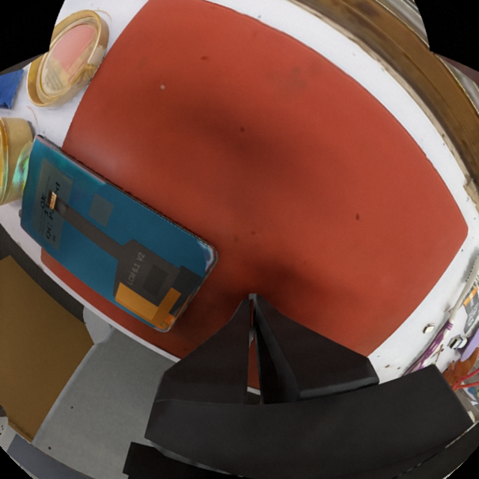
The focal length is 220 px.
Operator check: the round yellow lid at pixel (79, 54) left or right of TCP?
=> left
